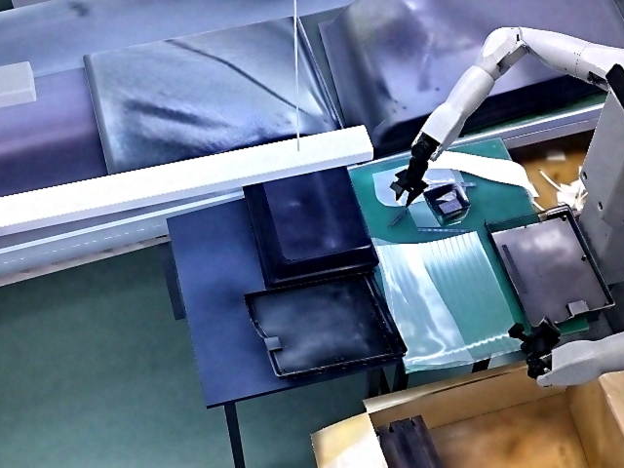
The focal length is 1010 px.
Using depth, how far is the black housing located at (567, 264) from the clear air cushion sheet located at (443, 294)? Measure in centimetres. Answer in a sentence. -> The distance separating the black housing located at (567, 264) and the clear air cushion sheet located at (443, 294) is roughly 44 cm.
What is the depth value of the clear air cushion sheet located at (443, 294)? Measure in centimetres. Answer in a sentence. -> The z-distance from the camera to the clear air cushion sheet located at (443, 294) is 327 cm.
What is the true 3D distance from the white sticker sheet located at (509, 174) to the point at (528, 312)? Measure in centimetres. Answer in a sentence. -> Between the white sticker sheet located at (509, 174) and the point at (528, 312), the distance is 56 cm.
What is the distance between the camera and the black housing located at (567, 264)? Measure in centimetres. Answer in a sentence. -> From the viewpoint of this photo, the black housing located at (567, 264) is 334 cm away.
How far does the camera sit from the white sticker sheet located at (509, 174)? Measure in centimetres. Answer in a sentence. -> As far as I can tell, the white sticker sheet located at (509, 174) is 354 cm from the camera.
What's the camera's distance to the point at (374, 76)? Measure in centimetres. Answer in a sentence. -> In this image, the depth of the point at (374, 76) is roughly 363 cm.
